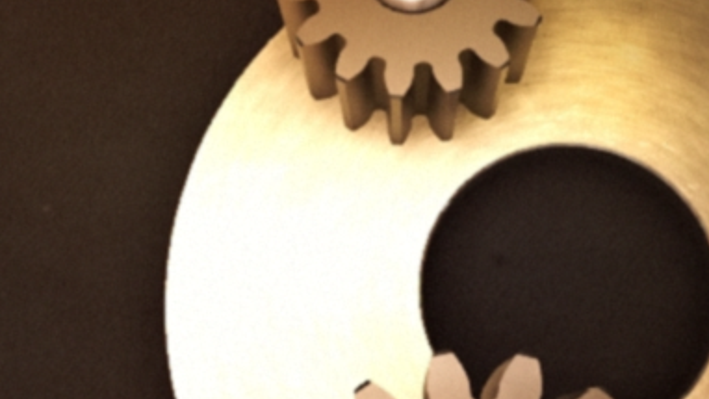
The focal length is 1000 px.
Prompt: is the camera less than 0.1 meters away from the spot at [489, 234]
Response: no

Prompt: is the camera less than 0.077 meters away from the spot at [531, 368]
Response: no

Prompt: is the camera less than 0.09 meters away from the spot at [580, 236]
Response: no

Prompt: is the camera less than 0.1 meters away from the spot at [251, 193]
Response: no

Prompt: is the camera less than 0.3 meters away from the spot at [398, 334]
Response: yes

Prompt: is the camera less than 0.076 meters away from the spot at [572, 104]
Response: no

